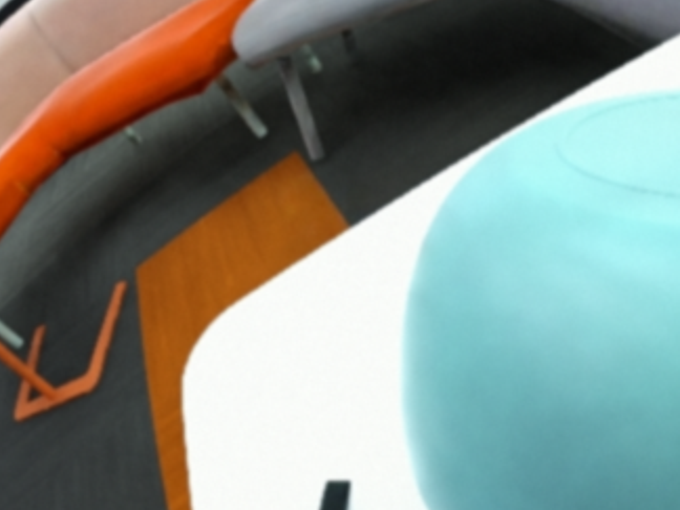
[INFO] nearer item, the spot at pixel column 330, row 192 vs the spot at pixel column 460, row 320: the spot at pixel column 460, row 320
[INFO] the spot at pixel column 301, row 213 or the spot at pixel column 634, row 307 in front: the spot at pixel column 634, row 307
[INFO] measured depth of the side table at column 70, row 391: 1.58 metres
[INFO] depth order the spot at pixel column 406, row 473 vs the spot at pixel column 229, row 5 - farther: the spot at pixel column 229, row 5
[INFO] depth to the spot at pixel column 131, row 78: 1.61 metres
